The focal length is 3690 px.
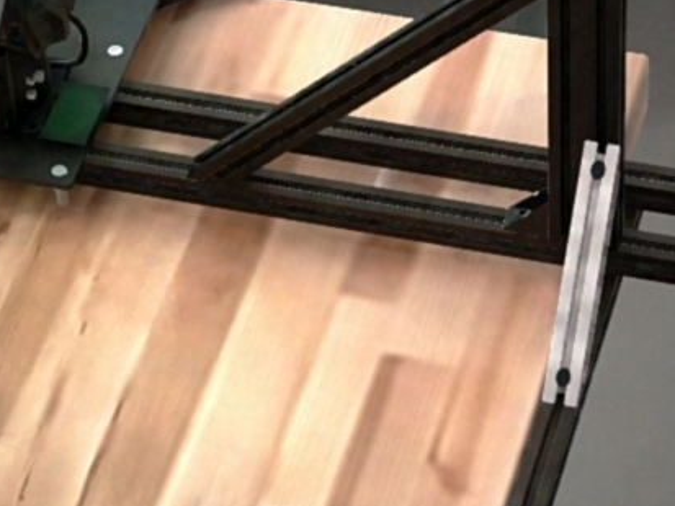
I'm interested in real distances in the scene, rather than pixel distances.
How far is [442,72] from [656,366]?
38.65 inches

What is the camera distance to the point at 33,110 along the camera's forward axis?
2.161 m

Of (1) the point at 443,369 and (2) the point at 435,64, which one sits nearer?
(1) the point at 443,369

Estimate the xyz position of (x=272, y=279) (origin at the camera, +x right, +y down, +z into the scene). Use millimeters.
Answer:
(-37, 15, 2107)

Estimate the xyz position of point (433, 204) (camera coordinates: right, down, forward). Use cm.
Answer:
(5.5, -2.8, 211.6)

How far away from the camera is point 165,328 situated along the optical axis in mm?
2083

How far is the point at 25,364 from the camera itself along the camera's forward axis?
2.067 meters

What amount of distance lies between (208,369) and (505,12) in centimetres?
26.6

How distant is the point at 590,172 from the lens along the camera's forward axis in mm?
2028

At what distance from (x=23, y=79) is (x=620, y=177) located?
0.354 meters

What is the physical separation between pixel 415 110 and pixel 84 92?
0.198m

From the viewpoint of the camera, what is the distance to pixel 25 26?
207.8 cm

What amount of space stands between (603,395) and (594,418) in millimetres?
28

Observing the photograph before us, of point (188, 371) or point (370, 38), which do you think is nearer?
point (188, 371)

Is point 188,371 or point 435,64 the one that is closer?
point 188,371

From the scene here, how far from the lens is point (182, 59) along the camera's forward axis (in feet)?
7.350

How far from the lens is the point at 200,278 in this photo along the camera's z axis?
2.110 m

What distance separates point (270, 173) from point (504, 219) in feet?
0.458

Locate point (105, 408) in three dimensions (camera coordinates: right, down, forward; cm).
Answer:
(-12.9, 8.6, 204.2)

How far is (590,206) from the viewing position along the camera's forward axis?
6.674ft

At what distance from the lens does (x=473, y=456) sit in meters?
2.007
